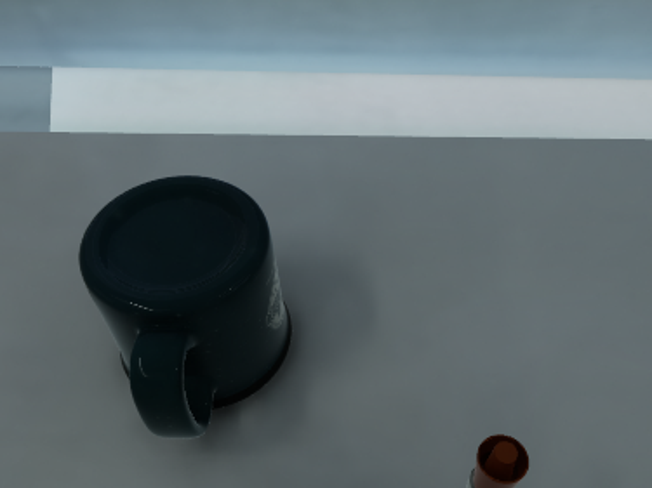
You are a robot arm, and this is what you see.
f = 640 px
The real-world length of the dark green mug comes to approximately 0.131 m.
The width across the dark green mug works out to 0.090 m.
Seen from the camera, the dark green mug lies at a depth of 0.308 m.
